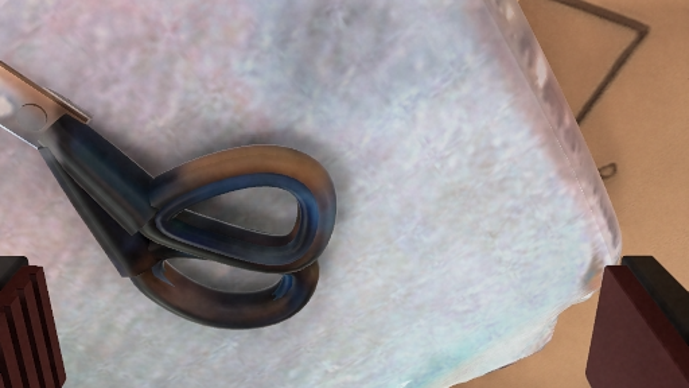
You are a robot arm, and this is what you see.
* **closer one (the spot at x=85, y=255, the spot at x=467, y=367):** The spot at x=85, y=255
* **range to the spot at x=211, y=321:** 0.228 m
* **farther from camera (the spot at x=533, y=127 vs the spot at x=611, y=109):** The spot at x=611, y=109
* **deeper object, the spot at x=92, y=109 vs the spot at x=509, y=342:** The spot at x=509, y=342
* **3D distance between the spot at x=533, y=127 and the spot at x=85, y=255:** 0.159 m
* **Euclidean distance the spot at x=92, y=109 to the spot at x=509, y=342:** 0.204 m
